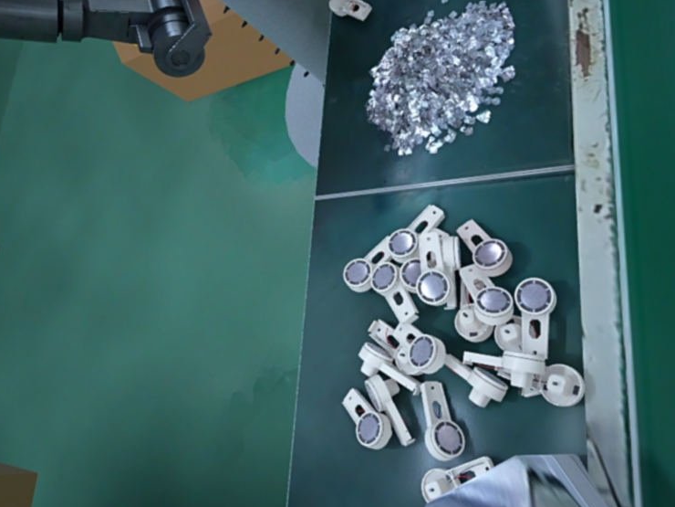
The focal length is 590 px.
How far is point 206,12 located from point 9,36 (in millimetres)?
1233

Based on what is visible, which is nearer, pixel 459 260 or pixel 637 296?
pixel 637 296

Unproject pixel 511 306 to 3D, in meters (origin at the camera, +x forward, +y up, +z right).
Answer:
(0.695, -0.060, 0.198)

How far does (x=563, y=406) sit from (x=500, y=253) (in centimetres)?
18.2

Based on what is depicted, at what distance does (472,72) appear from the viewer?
2.743ft

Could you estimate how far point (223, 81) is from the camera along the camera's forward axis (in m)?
2.105

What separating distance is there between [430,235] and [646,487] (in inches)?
13.82

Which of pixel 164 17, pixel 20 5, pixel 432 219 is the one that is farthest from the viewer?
pixel 432 219

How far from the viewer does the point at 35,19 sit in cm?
67.1

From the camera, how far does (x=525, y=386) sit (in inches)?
25.94

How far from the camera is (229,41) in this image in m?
1.866

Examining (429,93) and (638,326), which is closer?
(638,326)

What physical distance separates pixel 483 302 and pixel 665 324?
0.609 ft

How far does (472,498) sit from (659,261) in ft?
1.088

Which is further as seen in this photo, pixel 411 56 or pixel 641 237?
pixel 411 56

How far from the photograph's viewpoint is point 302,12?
3.678 ft

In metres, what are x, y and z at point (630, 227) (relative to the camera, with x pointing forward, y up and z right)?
(0.692, 0.031, 0.333)

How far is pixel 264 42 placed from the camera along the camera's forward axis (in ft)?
6.123

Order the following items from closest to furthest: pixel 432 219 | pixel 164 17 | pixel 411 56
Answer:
pixel 164 17 → pixel 432 219 → pixel 411 56

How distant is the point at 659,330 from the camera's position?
65.4 centimetres

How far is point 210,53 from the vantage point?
6.344ft

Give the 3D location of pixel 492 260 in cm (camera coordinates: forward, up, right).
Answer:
(72.7, -0.8, 18.6)

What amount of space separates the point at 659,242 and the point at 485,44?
36.1cm
